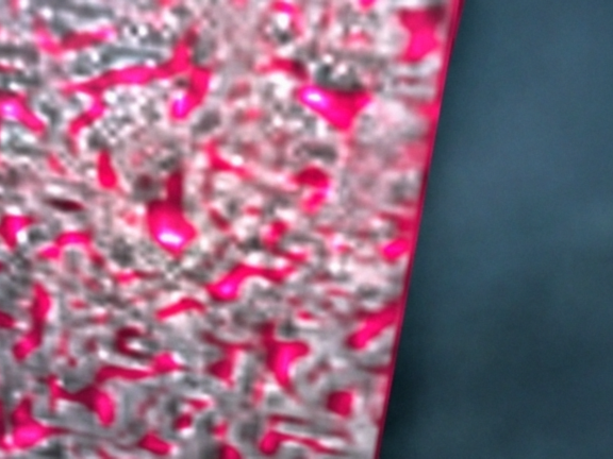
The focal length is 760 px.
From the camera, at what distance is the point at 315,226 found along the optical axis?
9.8 centimetres

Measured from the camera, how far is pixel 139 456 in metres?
0.12

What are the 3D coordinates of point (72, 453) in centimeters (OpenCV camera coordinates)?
(-3.5, 3.3, 11.5)

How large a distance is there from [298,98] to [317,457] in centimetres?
5.4

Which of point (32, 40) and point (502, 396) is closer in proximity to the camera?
point (32, 40)

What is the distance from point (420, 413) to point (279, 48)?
0.06 m

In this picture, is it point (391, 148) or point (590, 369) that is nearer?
point (391, 148)

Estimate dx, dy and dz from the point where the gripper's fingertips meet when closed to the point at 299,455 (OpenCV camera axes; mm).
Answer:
(-3, 16, 29)

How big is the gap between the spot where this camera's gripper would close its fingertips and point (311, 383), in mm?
24

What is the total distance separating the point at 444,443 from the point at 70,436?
2.28 inches

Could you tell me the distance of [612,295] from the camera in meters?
0.11

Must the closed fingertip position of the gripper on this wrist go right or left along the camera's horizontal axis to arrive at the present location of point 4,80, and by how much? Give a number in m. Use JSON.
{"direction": "left", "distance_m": 0.038}

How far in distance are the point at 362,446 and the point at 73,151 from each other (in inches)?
2.28

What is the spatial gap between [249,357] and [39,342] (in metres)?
0.03

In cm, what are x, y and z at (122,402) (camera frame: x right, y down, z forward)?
(-2.6, 2.5, 11.1)

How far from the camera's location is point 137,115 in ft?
0.30

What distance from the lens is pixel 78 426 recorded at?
113 millimetres

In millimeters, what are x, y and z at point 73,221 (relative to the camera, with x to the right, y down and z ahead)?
(-30, -1, 99)

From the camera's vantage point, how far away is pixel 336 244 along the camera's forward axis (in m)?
0.10

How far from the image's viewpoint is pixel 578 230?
0.11 meters

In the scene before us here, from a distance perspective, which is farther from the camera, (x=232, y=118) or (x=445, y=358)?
(x=445, y=358)

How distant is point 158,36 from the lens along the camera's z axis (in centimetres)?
8.9

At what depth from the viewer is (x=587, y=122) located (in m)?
0.10

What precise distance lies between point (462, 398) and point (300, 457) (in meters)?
0.03
